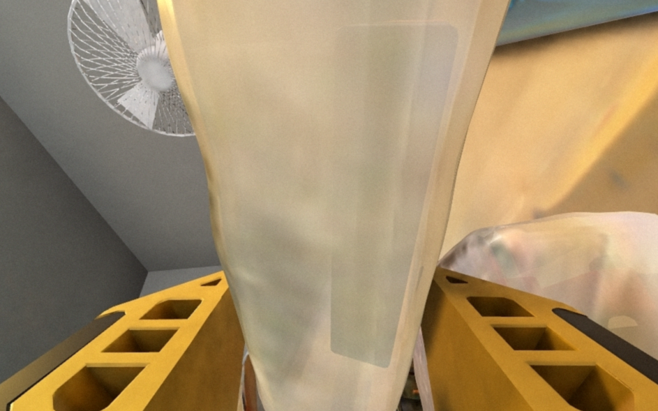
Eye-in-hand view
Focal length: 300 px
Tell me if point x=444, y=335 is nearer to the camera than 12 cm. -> yes
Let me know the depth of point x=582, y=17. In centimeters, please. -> 16.6
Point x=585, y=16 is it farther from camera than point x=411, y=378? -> no
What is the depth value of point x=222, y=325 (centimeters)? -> 7.2
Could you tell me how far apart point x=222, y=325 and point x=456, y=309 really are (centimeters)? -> 5.5
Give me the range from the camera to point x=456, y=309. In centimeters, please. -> 6.5
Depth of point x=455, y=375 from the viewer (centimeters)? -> 6.5
